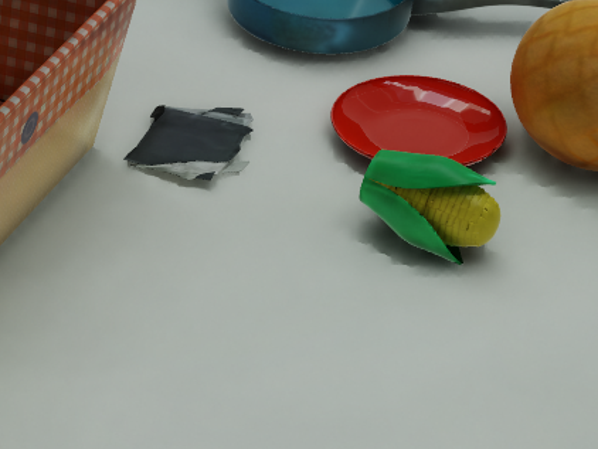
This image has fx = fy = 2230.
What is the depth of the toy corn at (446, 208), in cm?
115.4
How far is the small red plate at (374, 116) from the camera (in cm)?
123.5
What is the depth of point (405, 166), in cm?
113.5
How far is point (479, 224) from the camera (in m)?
1.127
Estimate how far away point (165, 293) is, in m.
1.109
